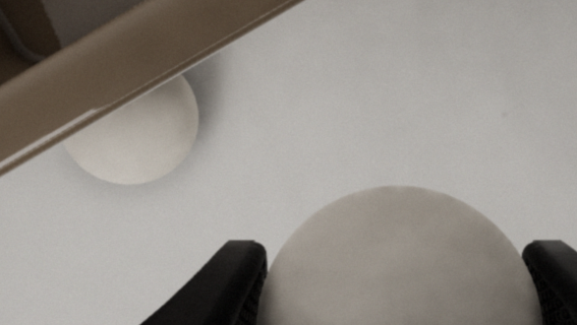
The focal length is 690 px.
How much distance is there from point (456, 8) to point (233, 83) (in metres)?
0.078

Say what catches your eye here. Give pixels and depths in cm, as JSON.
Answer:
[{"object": "white table tennis ball", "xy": [421, 278], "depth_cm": 8.1}]

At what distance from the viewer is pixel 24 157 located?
145 millimetres

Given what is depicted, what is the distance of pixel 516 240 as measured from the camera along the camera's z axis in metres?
0.228

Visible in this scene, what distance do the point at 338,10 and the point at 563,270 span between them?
153 millimetres

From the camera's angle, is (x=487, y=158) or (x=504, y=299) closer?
(x=504, y=299)

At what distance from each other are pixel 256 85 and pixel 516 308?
15.9 centimetres

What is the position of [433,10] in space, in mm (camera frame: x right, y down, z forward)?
(48, -50, 224)

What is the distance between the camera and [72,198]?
0.789 ft

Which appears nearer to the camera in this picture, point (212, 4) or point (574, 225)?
point (212, 4)

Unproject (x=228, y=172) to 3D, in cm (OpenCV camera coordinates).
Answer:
(-2.0, 0.3, 23.5)

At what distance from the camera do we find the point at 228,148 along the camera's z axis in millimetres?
234

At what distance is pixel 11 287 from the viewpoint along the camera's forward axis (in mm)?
245

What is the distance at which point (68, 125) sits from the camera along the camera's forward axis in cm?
14.3

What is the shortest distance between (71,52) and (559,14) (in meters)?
0.156

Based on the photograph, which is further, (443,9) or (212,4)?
(443,9)

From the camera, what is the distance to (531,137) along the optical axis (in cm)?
22.5

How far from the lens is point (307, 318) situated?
3.33 inches
